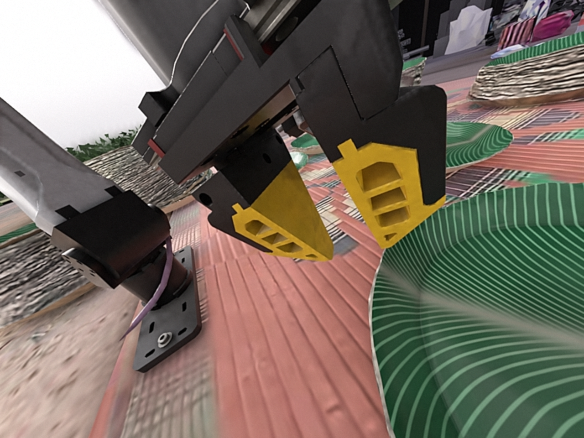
Question: From the camera, how far is the point at (500, 324) (centimeters)?
Answer: Around 12.0 centimeters

Question: The point at (70, 400) — depth (centimeters)?
Answer: Around 18.7 centimeters

Question: Can you tell how far the plate at (465, 140) is from the camera (centimeters)?
Answer: Around 40.4 centimeters

Question: Estimate how far from the lens the point at (37, 335) is. (Unit: centimeters)
Answer: Around 28.3 centimeters

Question: From this vantage point, how far off is the point at (339, 77) (centimeters)?
Answer: Around 3.3 centimeters

Question: Which is nearer to the camera, would you say: the point at (582, 219) or the point at (262, 246)?
Answer: The point at (262, 246)

